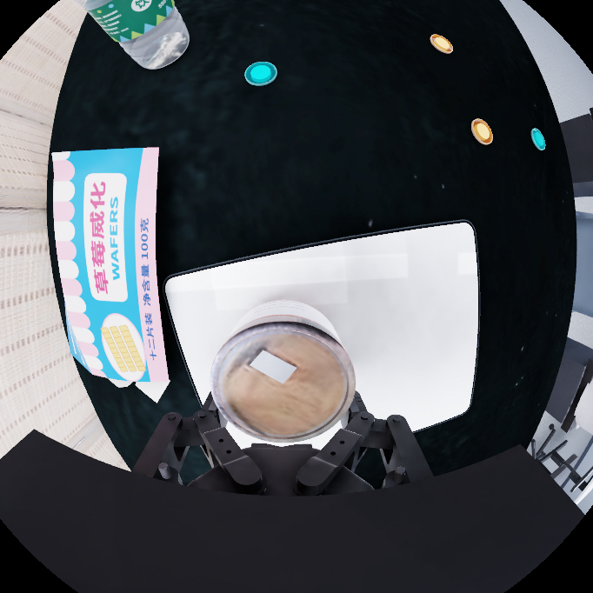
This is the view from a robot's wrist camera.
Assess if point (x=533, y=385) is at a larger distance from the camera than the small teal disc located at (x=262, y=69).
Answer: yes
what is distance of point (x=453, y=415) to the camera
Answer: 24.6 centimeters
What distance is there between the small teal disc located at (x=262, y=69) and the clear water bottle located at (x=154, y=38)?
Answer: 10.9 centimeters
